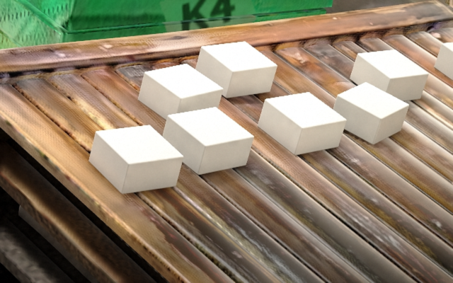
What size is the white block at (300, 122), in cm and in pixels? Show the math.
Real span ≈ 6.8 cm
Endpoints: (267, 98), (334, 147)
Apparent span = √((334 − 267)² + (147 − 98)²) = 83 px
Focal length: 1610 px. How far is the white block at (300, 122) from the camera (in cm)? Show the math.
Depth = focal length × real span / apparent span = 1610 × 6.8 / 83 = 131.9 cm
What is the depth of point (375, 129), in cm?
131.2
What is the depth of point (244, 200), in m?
1.19
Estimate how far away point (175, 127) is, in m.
1.21
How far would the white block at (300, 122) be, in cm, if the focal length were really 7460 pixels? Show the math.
Depth = focal length × real span / apparent span = 7460 × 6.8 / 83 = 611.2 cm
